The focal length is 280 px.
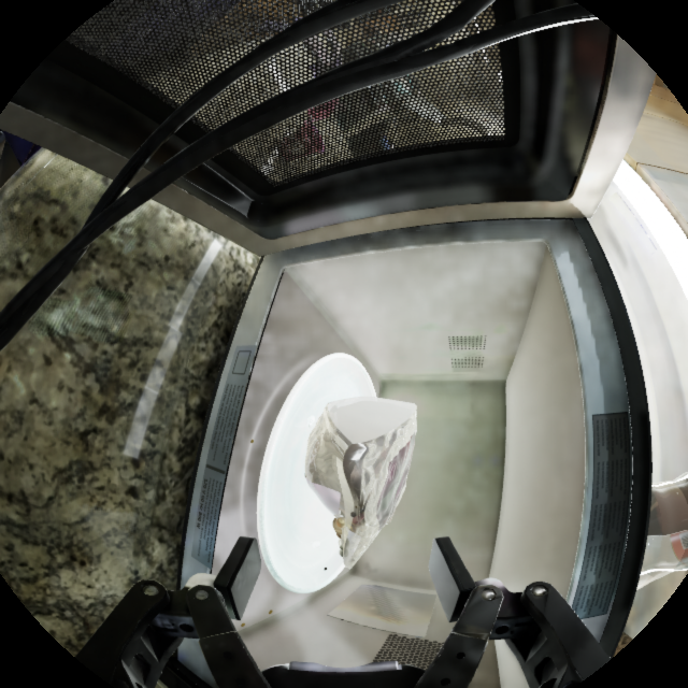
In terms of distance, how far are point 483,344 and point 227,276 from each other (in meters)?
0.278

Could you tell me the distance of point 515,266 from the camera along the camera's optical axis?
0.599ft

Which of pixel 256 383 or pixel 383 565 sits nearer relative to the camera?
pixel 256 383

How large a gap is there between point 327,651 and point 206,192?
347mm

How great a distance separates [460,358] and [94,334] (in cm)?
37.0

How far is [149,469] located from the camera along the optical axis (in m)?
0.156

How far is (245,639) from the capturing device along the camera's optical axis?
0.129 meters

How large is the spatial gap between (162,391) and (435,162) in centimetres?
23.1

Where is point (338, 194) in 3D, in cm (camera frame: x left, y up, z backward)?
(0.4, 9.1, -15.7)

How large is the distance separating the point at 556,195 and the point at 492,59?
89 millimetres

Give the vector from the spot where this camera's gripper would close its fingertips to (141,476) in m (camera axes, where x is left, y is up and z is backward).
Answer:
(0.141, 0.004, -0.034)

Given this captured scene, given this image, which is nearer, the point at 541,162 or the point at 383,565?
the point at 541,162

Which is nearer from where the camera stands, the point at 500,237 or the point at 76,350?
the point at 76,350

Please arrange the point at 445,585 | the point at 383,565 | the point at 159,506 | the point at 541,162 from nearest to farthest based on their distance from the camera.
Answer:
1. the point at 445,585
2. the point at 541,162
3. the point at 159,506
4. the point at 383,565

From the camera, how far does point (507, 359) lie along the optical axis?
320 mm

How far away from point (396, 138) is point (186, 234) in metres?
0.172

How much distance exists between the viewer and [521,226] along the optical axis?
0.518 feet

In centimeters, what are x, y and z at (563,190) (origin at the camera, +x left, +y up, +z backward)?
(-12.5, 8.7, -11.1)

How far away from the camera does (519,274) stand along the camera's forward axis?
0.189 meters

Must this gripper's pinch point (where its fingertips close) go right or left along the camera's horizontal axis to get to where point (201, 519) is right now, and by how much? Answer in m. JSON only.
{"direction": "left", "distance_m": 0.095}

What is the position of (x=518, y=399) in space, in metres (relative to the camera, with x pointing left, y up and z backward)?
(-0.202, -0.064, -0.282)

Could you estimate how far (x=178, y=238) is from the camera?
7.35 inches

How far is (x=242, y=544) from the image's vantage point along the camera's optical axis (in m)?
0.095

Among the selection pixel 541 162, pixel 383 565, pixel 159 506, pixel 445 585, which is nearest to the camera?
pixel 445 585

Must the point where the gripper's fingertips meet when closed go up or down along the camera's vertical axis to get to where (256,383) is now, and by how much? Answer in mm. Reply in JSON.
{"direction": "up", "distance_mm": 68}

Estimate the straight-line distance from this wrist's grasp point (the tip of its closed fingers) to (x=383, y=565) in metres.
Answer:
0.322

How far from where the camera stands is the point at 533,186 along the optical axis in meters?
0.116
